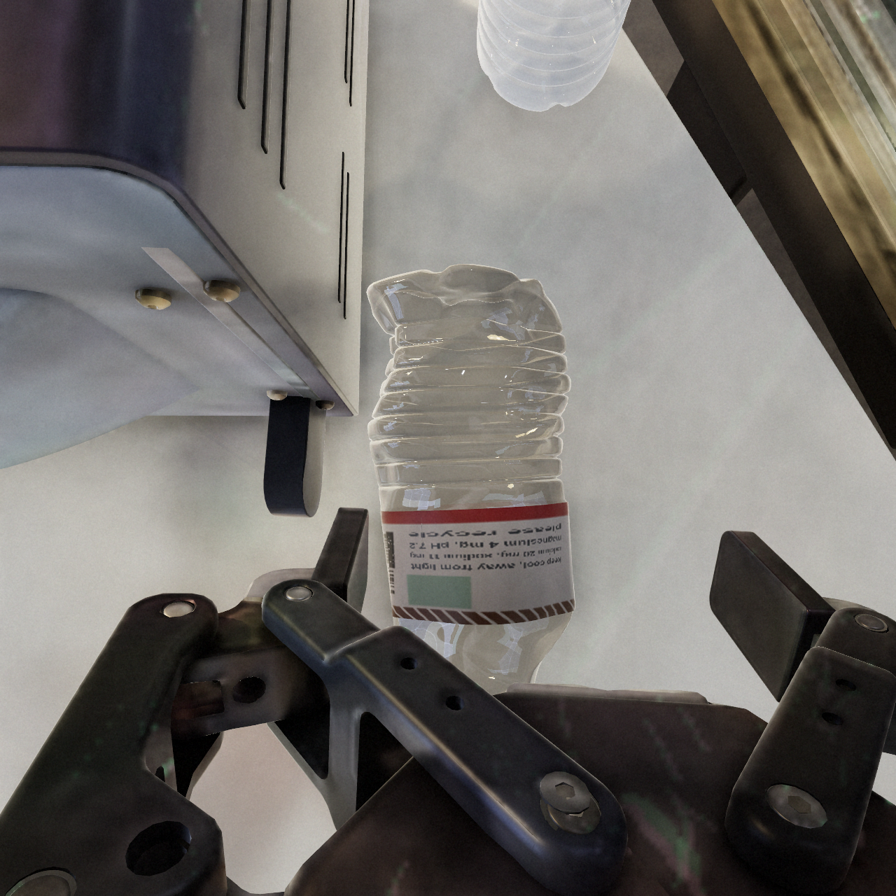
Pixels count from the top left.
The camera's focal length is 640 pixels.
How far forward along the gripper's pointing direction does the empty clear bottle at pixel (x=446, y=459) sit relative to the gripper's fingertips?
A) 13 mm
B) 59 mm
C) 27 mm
B

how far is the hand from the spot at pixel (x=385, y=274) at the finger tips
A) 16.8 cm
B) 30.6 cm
A

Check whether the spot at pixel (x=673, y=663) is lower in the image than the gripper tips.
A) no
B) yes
B

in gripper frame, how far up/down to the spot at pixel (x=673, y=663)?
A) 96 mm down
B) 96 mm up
A

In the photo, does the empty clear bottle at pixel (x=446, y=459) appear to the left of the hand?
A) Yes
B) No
A

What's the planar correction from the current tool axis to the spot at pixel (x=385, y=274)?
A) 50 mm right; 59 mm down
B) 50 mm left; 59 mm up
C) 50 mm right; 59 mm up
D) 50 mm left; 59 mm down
B

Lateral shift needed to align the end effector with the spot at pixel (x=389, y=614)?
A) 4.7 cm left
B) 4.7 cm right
A

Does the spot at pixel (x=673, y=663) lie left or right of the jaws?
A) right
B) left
A

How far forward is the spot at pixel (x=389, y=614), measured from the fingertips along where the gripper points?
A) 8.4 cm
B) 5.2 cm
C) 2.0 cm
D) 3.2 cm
A

